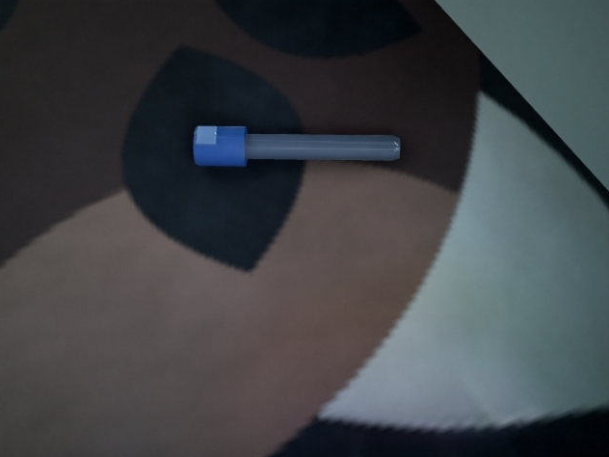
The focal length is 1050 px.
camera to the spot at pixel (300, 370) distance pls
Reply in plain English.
I'd estimate 582 millimetres.

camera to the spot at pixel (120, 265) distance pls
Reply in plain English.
I'd estimate 618 millimetres.

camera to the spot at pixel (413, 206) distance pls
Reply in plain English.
I'd estimate 617 millimetres.

